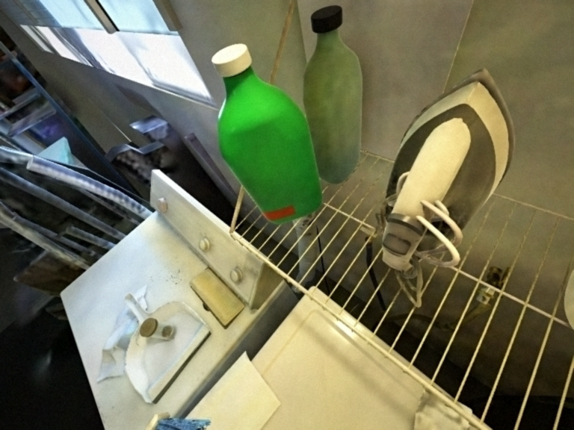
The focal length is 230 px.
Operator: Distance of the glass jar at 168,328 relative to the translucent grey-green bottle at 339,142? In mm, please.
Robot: 749 mm
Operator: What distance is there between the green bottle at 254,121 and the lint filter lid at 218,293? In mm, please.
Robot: 672 mm
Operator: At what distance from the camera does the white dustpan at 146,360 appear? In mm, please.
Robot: 722 mm
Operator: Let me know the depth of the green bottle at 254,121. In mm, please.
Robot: 249 mm
